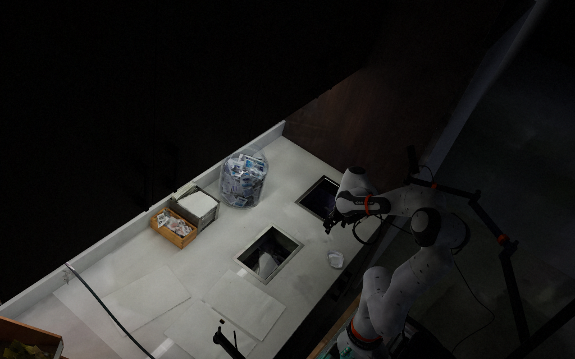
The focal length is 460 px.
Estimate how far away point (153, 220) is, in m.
1.915
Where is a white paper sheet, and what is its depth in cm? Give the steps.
Location: (237, 304)
Opposite edges: (216, 283), (273, 324)
Size in pixels = sqrt((273 - 216)^2 + (324 - 283)^2) = 70 px
Real size: about 27.8 cm
Distance from the camera = focal length * real size / size in pixels = 460 * 27.8 / 70 = 182.7 cm
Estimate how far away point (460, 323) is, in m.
2.998
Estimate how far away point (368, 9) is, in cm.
178.8
